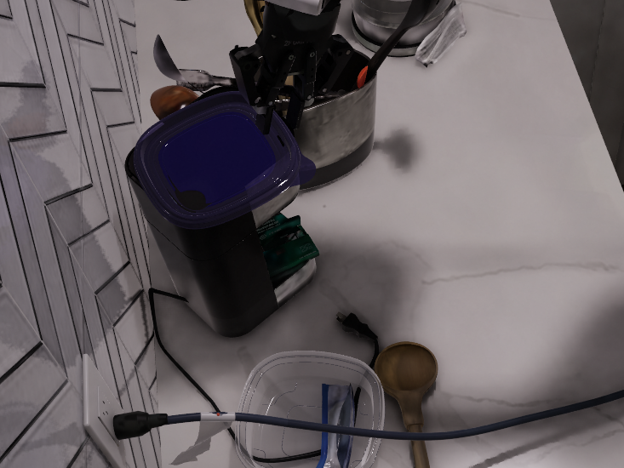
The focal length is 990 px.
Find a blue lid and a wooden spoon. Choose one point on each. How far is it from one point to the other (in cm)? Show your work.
Blue lid: pixel (198, 154), depth ≈ 110.3 cm
Wooden spoon: pixel (404, 374), depth ≈ 120.3 cm
Gap across the image ≈ 34.6 cm
Depth gap = 120.3 - 110.3 = 10.0 cm
Distance = √(gap across the image² + depth gap²) = √(34.6² + 10.0²) = 36.0 cm
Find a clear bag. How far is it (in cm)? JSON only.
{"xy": [449, 31], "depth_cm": 147.0}
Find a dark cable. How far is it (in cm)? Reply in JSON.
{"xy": [380, 433], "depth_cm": 104.2}
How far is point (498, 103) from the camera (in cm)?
140.6
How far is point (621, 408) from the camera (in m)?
1.145
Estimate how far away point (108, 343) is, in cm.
104.5
